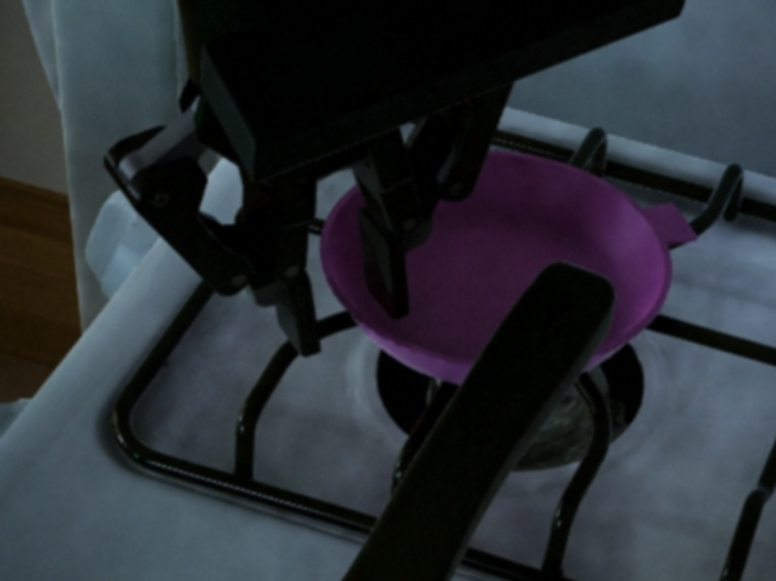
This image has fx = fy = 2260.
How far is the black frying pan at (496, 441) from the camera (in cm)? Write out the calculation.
Physical span ≈ 2.6 cm
Edges: (437, 421), (513, 468)
Span in the image = √((513 - 437)² + (468 - 421)²) = 89 px
Depth = focal length · physical span / span in the image = 2260 · 2.6 / 89 = 66.0 cm
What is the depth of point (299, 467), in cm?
83.1
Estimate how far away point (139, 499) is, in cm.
78.0
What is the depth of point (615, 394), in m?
0.950
